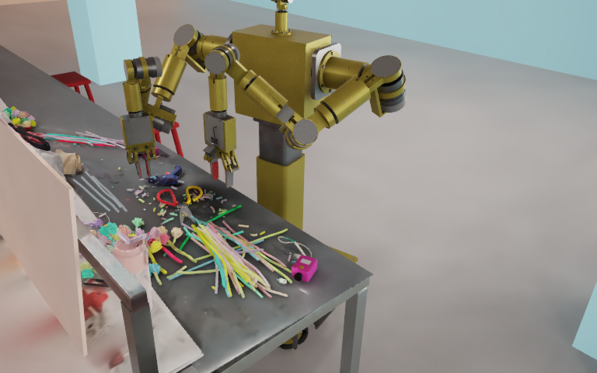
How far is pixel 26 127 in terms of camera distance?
2.16 meters

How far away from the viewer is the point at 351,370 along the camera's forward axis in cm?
149.5

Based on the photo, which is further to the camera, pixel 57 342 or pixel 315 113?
pixel 315 113

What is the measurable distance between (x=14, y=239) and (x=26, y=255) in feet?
0.33

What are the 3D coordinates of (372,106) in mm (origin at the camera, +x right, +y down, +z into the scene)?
(234, -253, 1590)

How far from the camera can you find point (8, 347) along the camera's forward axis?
109.3 cm

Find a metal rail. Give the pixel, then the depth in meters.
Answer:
(137, 308), 0.856 meters

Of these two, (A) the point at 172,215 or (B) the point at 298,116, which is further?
(A) the point at 172,215

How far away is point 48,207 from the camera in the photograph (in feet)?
3.33

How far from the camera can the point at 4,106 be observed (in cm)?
239.4

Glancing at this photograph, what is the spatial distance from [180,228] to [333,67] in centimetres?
68.7

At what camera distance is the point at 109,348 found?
1097mm

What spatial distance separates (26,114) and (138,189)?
0.87 metres

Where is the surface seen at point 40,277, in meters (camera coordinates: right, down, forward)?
(-0.619, 0.219, 1.209)

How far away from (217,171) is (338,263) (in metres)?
0.45

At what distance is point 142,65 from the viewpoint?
1.51 meters

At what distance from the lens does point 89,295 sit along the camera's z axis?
1.25 m

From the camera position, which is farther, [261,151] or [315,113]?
[261,151]

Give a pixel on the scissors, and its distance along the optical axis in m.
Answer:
(185, 210), 1.605 m
